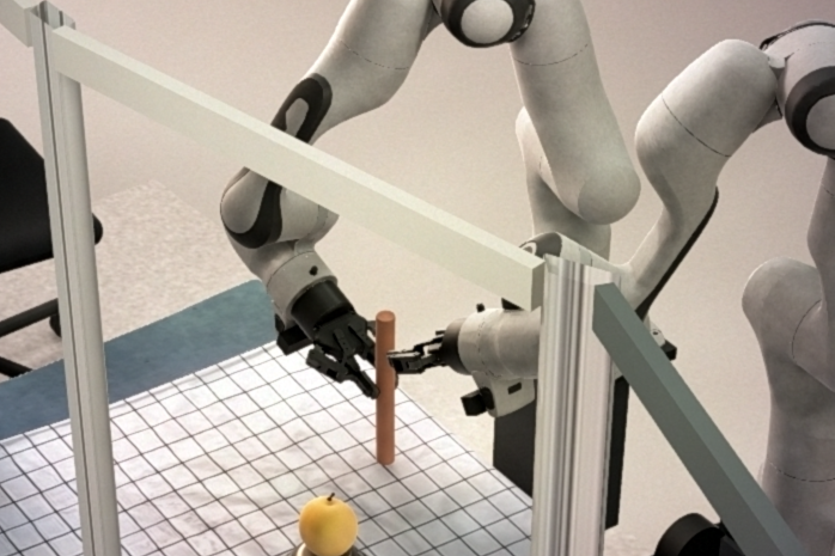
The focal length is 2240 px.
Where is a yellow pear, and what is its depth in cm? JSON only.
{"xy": [328, 537], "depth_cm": 281.1}
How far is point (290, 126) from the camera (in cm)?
291.3
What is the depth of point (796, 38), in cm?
259.6
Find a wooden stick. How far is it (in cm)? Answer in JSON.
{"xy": [383, 451], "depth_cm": 304.6}
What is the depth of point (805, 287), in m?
2.730
